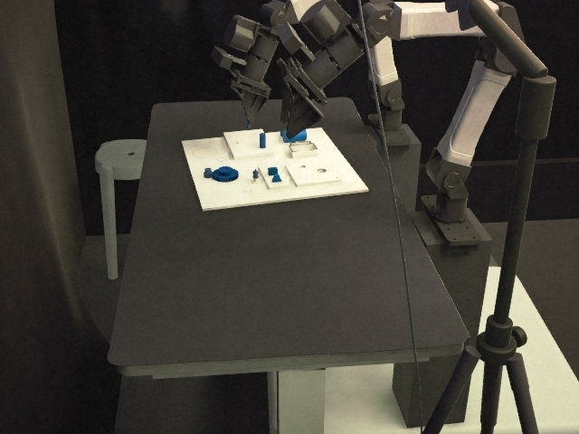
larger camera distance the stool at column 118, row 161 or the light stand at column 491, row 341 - the stool
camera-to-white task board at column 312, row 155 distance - 1.8 metres
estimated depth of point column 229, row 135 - 1.9 metres
